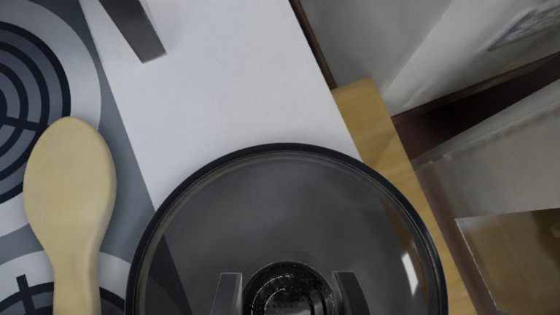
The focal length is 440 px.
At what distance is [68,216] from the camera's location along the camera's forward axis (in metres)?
0.18

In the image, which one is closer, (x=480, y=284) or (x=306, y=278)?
(x=306, y=278)

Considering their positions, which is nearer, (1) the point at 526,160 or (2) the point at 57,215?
(2) the point at 57,215

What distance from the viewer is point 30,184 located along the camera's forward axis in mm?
181

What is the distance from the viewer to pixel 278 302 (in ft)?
0.46

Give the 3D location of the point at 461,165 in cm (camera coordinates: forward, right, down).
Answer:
(77.5, 32.3, 1.4)

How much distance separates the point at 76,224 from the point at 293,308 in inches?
3.79

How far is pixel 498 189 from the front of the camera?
68.9 centimetres

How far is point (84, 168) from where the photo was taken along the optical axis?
182 millimetres

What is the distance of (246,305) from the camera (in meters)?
0.14

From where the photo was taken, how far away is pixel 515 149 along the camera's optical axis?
23.97 inches

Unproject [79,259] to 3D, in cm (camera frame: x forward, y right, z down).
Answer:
(17.3, -8.0, 4.0)

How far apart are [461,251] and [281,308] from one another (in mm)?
882

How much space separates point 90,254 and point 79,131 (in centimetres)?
5.3

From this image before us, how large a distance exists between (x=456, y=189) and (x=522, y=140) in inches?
10.10

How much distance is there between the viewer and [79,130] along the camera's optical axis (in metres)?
0.19

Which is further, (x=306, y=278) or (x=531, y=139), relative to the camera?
(x=531, y=139)

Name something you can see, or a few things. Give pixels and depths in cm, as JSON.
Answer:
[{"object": "wooden spoon", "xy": [74, 161], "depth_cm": 18.4}]
